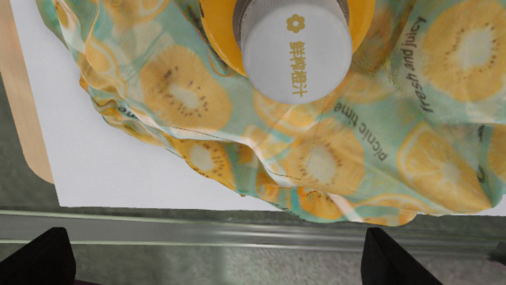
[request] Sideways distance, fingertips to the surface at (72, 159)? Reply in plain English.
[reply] The arm's lateral step to align the jaws with the surface at (72, 159) is 11.9 cm left.
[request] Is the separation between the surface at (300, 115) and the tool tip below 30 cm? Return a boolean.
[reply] true
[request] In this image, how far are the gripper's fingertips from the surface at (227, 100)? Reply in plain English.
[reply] The straight-line distance between the gripper tips and the surface at (227, 100) is 12.5 cm.
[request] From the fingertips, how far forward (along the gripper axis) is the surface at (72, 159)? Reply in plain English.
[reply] Looking down the gripper's axis, the fingertips are behind the surface at (72, 159) by 19.9 cm.
